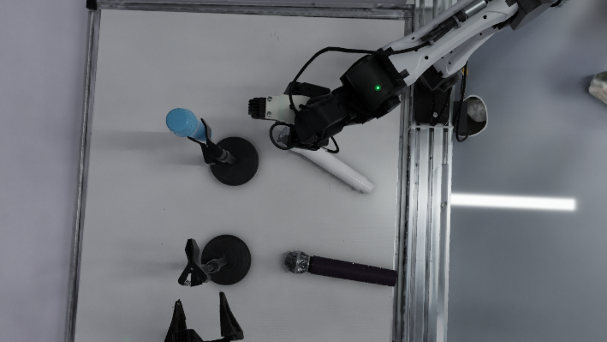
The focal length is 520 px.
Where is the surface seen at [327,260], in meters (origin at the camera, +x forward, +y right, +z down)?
(1.120, 0.051, 0.191)

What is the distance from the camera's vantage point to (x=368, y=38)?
1185 millimetres

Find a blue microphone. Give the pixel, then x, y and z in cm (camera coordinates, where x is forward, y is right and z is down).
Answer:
[192, 129], at (83.4, -17.8, -6.7)

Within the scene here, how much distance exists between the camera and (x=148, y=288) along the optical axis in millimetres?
1170

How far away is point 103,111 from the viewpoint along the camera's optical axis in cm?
120.5

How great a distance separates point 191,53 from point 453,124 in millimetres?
611

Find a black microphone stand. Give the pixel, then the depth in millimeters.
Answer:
(233, 152), 1162 millimeters

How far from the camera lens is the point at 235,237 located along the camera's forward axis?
1.160 m

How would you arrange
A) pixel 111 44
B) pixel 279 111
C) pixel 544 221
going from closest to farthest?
pixel 279 111, pixel 544 221, pixel 111 44

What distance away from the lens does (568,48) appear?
116.2 cm

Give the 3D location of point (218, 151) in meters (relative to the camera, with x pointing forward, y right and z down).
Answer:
(0.930, -0.151, -0.035)

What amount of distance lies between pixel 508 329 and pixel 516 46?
0.616m

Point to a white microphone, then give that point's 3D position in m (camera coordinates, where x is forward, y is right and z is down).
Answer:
(335,167), at (1.133, 0.068, -0.007)

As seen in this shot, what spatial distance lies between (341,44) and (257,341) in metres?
0.688

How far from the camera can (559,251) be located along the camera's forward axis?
1.132 meters

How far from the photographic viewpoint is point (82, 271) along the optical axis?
1.180m

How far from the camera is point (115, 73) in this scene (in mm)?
1210

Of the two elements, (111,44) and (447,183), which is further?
(111,44)

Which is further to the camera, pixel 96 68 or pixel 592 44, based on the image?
pixel 96 68

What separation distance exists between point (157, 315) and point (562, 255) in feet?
2.940

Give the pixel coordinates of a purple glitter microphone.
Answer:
(345, 270)
